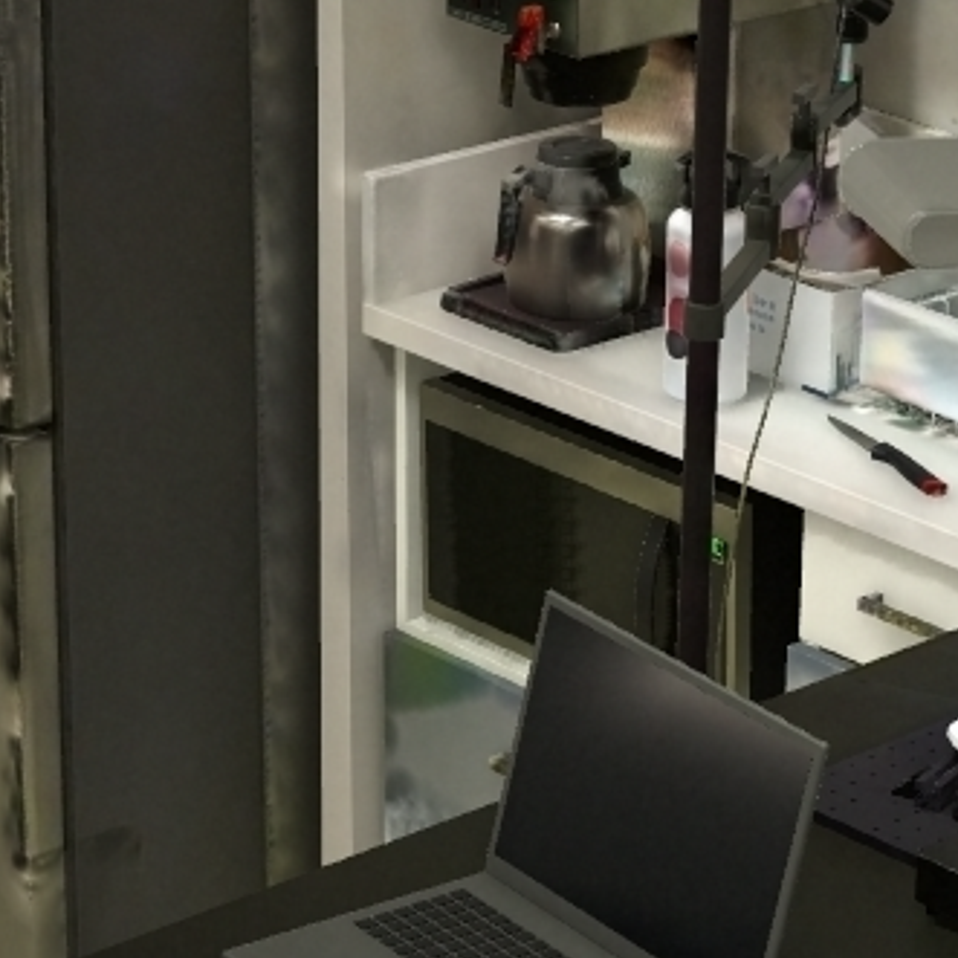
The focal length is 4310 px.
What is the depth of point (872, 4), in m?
4.016
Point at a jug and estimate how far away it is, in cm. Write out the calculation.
Position in the image: (577, 256)
Edge pixels: (571, 136), (571, 320)
Size in pixels = 320 − 136 = 184 px
Actual size ≈ 21.0 cm
Depth = focal length × actual size / size in pixels = 4310 × 21.0 / 184 = 491.9 cm
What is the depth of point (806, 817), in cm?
323.7
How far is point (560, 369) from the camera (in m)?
4.710
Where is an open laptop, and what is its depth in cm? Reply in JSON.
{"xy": [580, 947], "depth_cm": 340.8}
